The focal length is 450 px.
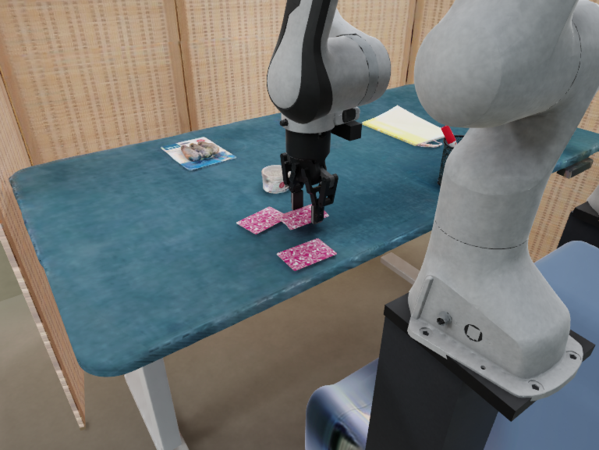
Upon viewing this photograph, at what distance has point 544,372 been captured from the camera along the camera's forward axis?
0.52 metres

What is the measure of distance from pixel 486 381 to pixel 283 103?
1.341 ft

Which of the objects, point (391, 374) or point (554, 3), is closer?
point (554, 3)

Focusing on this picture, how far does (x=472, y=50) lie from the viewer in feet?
1.19

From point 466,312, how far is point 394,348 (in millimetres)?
163

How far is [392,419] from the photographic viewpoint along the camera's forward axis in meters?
0.72

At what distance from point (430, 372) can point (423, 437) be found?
13.0 cm

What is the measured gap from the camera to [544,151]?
0.47 m

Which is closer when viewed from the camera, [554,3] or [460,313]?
[554,3]

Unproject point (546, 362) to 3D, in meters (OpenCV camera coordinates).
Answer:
(0.283, 0.157, 0.510)

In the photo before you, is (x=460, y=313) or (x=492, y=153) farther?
(x=460, y=313)

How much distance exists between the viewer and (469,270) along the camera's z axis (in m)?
0.52

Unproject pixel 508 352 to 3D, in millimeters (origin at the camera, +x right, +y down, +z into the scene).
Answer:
(238, 145, 507)

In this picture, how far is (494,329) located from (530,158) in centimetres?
19.5

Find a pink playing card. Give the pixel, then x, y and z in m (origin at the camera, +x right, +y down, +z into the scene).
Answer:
(291,255), at (-0.014, 0.051, 0.743)

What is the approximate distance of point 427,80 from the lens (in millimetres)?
397

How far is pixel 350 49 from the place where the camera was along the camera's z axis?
0.57m

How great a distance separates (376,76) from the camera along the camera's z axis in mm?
590
